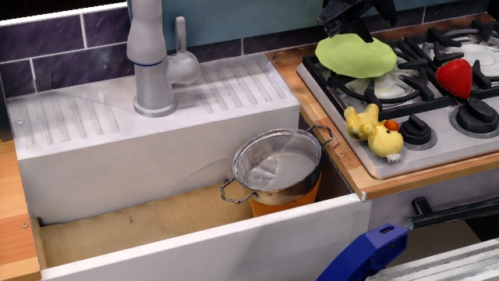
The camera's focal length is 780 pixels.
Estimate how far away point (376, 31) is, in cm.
103.8
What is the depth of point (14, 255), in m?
0.719
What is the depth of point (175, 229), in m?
0.882
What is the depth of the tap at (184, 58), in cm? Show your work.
True size ≈ 7.5 cm
Edges: (178, 17), (188, 83)
Apparent size = √((188 − 178)² + (83 − 17)²) = 67 px
Distance from the camera = focal length × true size ÷ apparent size = 780 × 7.5 ÷ 67 = 87.3 cm
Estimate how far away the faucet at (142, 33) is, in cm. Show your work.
True size ≈ 3.0 cm
Edges: (129, 33), (162, 33)
Apparent size = 162 − 129 = 33 px
Distance from the camera = focal length × true size ÷ apparent size = 780 × 3.0 ÷ 33 = 70.9 cm
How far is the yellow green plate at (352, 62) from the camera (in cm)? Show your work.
True size ≈ 9.6 cm
Edges: (316, 47), (396, 64)
Apparent size = √((396 − 316)² + (64 − 47)²) = 82 px
Distance from the camera = focal length × true size ÷ apparent size = 780 × 9.6 ÷ 82 = 91.3 cm
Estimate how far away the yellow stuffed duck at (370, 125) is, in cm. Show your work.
True size ≈ 7.0 cm
Edges: (346, 109), (402, 147)
Apparent size = √((402 − 346)² + (147 − 109)²) = 68 px
Distance from the camera = focal length × true size ÷ apparent size = 780 × 7.0 ÷ 68 = 80.3 cm
